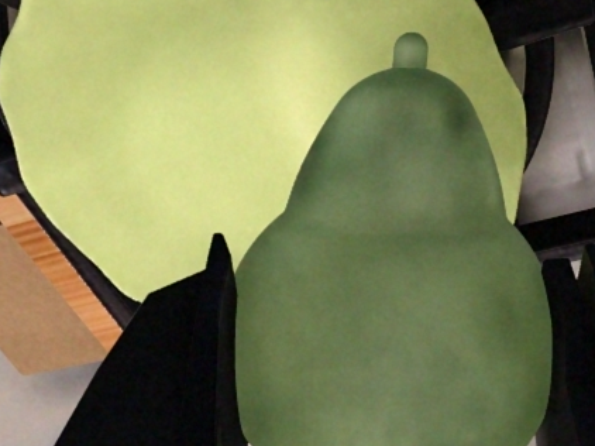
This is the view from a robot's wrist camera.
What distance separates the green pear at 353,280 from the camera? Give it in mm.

86 mm

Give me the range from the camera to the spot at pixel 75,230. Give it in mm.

176 mm

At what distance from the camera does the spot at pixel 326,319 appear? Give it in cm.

8.6 cm

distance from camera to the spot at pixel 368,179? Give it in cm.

8.8 cm

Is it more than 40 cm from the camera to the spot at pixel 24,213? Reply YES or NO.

NO

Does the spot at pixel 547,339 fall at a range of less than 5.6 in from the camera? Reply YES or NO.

YES

